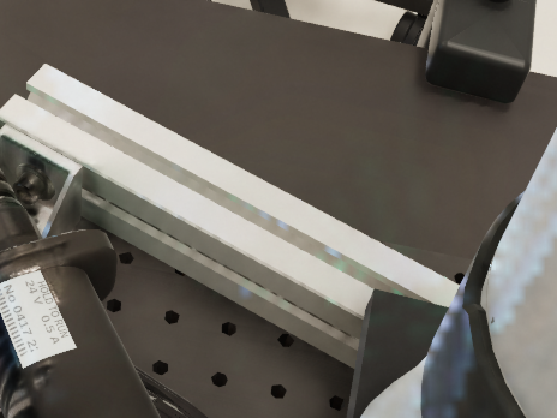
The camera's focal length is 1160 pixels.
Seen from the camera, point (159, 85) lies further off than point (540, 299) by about thirty-three centimetres.
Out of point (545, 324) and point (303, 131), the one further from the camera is point (303, 131).
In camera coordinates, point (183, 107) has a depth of fifty-nine centimetres.
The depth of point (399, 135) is sixty centimetres.
